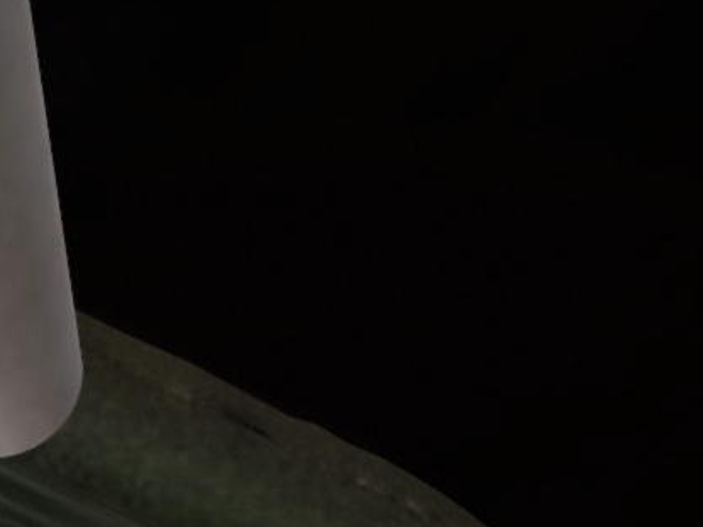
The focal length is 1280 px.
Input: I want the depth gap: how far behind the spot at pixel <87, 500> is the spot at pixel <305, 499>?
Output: Roughly 0.8 feet.
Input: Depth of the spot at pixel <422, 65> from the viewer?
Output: Roughly 3.5 feet.
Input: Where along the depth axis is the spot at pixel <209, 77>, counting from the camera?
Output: Roughly 3.5 feet.
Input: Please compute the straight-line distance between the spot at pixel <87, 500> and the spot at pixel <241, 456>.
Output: Roughly 0.9 feet.
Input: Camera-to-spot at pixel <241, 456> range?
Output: Roughly 5.4 feet.
